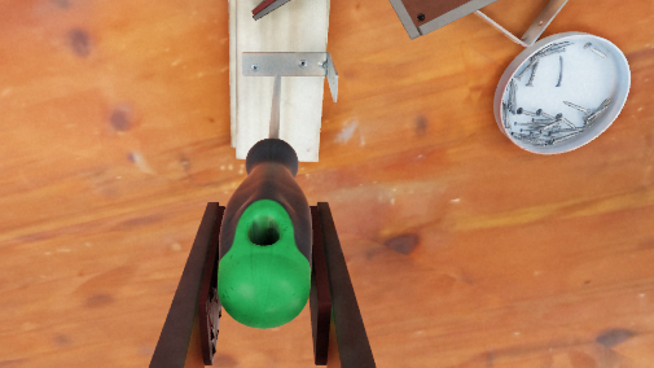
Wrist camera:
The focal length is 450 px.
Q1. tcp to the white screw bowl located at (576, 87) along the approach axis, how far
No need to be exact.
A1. 23 cm.

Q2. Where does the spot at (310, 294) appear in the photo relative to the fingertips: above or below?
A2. Below.

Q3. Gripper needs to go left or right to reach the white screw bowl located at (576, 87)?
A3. Right.

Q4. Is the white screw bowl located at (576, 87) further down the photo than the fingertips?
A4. No.

